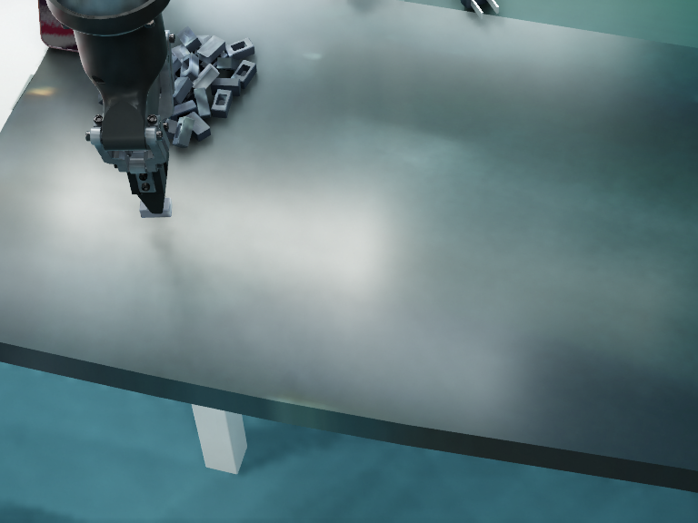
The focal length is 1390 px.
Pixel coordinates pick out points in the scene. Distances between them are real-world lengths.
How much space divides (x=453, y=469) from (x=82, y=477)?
43.7cm

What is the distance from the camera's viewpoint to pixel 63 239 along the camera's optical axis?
2.941ft

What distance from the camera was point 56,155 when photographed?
3.081 ft

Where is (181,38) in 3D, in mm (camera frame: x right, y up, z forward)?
(-119, 158, 984)

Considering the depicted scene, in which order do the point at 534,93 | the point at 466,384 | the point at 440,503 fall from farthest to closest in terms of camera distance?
1. the point at 440,503
2. the point at 534,93
3. the point at 466,384

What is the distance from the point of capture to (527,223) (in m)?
0.893

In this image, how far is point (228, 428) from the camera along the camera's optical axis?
154.3cm

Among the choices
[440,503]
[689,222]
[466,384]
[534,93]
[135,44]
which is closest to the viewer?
[135,44]

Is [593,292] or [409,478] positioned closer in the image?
[593,292]

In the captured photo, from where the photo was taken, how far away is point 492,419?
2.655 ft

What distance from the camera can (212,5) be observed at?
3.351 ft

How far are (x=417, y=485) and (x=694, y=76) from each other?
2.542 ft

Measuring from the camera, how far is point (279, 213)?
2.965ft

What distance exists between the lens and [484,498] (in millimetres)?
1605

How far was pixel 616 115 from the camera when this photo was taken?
37.24 inches

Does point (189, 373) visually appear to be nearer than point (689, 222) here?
Yes

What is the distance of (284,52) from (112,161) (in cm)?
22.5

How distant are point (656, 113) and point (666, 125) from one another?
0.013m

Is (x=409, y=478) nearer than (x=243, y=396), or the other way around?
(x=243, y=396)

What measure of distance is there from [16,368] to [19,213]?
33.73 inches

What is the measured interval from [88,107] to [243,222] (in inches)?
6.03

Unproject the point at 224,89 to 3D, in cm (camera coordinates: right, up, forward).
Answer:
(-8.6, 11.9, 96.1)

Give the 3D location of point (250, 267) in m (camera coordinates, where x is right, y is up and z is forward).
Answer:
(-0.062, -0.004, 0.879)
